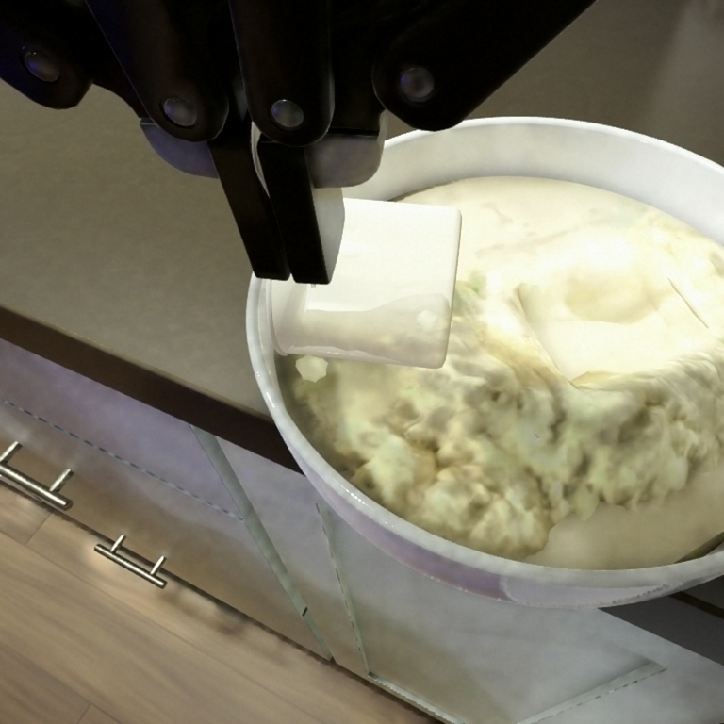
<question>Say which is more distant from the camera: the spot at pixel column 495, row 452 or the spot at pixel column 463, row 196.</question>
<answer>the spot at pixel column 463, row 196</answer>
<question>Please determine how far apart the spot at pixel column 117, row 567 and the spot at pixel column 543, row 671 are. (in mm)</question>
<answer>975 millimeters</answer>
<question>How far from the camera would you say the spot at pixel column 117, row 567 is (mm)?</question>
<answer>1126 millimeters</answer>
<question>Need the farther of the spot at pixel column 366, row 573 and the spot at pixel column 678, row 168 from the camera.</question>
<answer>the spot at pixel column 366, row 573</answer>
